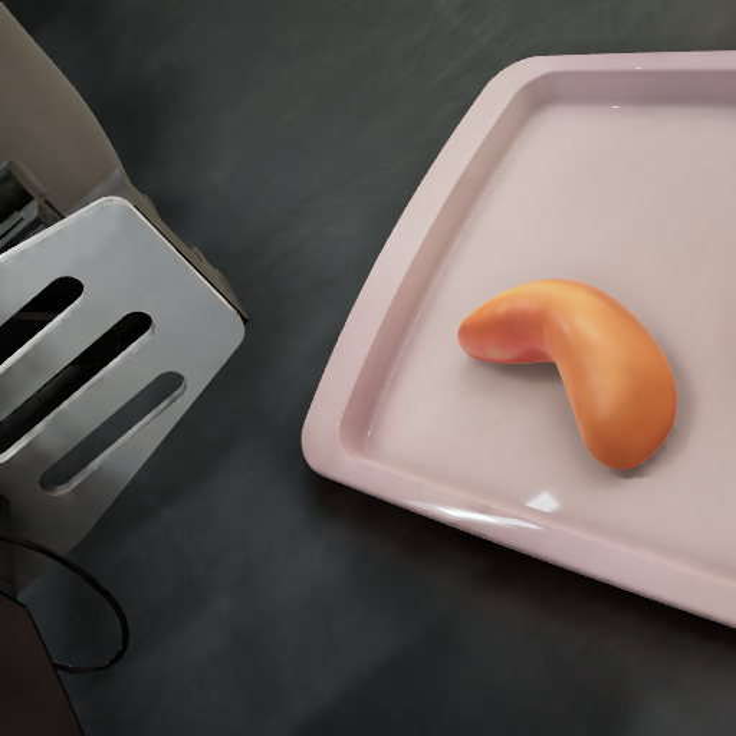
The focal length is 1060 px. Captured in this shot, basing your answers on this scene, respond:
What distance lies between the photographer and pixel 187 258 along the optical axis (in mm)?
210

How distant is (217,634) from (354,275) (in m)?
0.119

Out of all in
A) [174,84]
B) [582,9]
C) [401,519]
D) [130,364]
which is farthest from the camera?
[174,84]

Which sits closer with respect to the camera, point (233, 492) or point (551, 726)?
point (551, 726)

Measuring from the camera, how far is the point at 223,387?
0.341m

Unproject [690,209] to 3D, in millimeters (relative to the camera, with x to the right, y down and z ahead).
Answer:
(86, -42, 281)

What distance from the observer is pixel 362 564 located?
0.279m

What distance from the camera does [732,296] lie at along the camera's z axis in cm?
26.1

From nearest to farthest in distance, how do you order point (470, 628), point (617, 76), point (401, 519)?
point (470, 628) < point (401, 519) < point (617, 76)

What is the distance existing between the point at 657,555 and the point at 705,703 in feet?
0.107

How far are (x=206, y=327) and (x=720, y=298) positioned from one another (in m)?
0.130

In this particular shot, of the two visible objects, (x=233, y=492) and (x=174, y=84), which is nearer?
(x=233, y=492)

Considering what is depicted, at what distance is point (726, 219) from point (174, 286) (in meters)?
0.148

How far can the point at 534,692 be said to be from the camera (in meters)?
0.238

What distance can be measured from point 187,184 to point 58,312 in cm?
19.7

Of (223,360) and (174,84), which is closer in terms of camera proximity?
(223,360)

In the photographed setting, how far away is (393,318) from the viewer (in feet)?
1.006

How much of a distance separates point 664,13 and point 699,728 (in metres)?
0.215

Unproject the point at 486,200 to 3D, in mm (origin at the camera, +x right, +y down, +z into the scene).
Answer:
(36, -51, 323)

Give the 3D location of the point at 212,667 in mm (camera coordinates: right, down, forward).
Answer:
(-42, 81, 286)

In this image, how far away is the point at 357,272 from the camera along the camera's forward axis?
0.337m

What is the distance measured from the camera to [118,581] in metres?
0.320

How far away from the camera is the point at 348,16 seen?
0.414m
